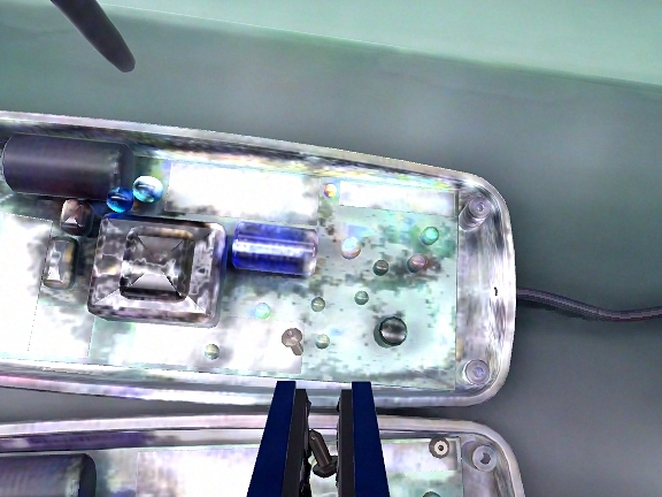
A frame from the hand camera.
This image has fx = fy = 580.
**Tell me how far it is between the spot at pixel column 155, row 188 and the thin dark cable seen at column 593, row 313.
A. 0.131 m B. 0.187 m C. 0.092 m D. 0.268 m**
A. 0.131 m

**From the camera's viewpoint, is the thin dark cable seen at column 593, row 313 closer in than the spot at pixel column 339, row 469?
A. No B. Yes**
A. No

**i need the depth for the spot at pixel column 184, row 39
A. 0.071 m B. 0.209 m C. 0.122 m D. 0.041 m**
B. 0.209 m

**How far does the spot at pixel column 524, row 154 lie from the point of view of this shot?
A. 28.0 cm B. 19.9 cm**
B. 19.9 cm

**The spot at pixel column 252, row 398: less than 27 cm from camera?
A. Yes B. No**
A. Yes

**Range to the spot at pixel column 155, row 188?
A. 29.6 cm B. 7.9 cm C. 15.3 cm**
C. 15.3 cm

